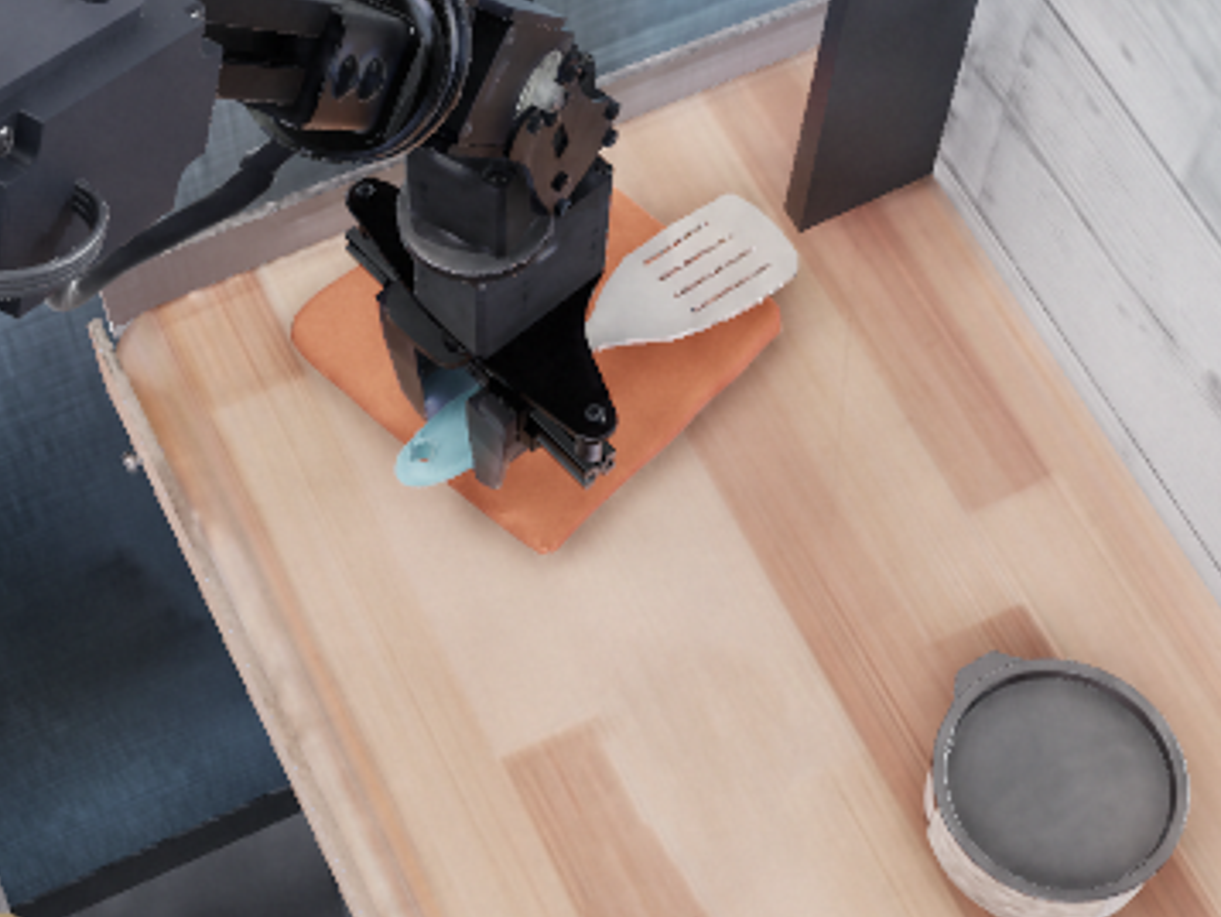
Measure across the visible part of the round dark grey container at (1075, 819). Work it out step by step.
True span: about 6.7 cm
Edge pixels: (930, 767), (1186, 822)
Apparent span = sqrt((1186 - 930)^2 + (822 - 767)^2) = 262 px
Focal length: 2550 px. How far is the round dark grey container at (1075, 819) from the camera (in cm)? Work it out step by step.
Depth = focal length * true span / apparent span = 2550 * 6.7 / 262 = 65.2 cm
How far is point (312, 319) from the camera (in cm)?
76.3
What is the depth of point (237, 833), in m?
1.23
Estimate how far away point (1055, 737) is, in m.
0.68
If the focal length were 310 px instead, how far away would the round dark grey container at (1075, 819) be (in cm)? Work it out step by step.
Depth = focal length * true span / apparent span = 310 * 6.7 / 262 = 7.9 cm
